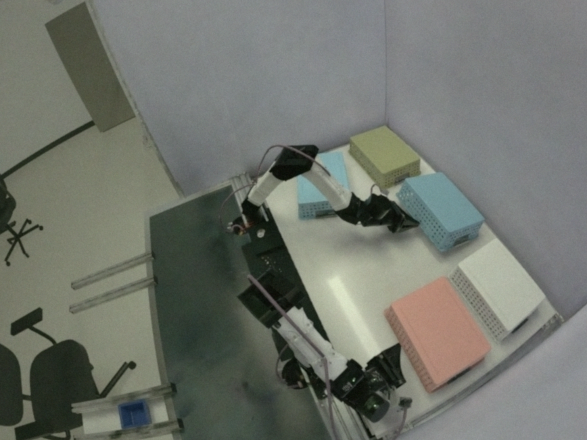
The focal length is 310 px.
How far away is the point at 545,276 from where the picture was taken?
2.590 ft

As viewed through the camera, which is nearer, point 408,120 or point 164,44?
point 164,44

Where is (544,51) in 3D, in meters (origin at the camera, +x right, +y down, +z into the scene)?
(0.623, -0.406, 0.506)

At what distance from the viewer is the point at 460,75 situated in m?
0.85

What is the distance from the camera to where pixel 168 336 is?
937mm

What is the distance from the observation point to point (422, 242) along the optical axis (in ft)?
3.35

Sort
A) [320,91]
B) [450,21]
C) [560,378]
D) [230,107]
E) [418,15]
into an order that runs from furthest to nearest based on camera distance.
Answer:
[320,91] > [230,107] > [418,15] > [450,21] > [560,378]

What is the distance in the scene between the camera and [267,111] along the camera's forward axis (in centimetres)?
121.3

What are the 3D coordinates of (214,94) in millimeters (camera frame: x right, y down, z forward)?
(-294, -464, 1067)

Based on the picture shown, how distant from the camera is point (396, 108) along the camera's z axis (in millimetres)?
1338

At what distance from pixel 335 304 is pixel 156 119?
2.961 feet

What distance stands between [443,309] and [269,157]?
96.8 cm

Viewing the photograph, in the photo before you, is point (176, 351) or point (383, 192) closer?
point (176, 351)

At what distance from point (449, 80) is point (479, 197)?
0.45m

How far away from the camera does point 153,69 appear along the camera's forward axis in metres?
0.89

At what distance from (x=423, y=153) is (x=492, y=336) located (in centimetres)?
84.0

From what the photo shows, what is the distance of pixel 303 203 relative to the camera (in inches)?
44.01

